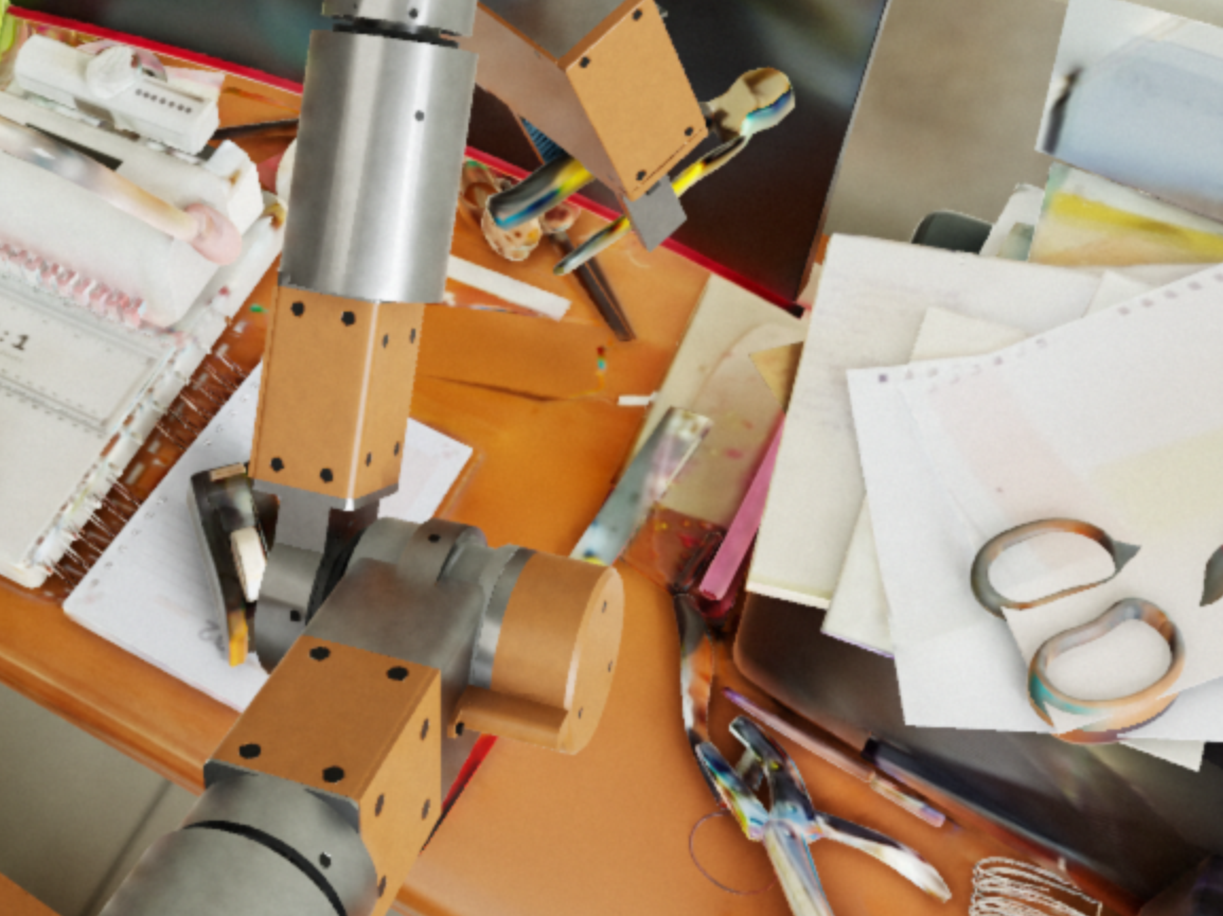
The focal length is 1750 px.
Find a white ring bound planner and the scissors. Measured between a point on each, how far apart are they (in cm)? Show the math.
White ring bound planner: pixel (151, 554), depth ≈ 105.1 cm
Scissors: pixel (1037, 685), depth ≈ 72.9 cm
Offset across the image ≈ 41.9 cm
Depth offset = 105.1 - 72.9 = 32.2 cm
Total distance = √(offset across the image² + depth offset²) = √(41.9² + 32.2²) = 52.8 cm
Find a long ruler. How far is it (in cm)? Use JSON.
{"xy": [647, 488], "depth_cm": 107.3}
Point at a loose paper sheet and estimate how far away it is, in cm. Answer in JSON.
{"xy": [1090, 427], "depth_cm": 80.9}
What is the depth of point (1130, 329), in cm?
84.2
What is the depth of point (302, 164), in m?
0.581
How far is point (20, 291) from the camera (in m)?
1.152
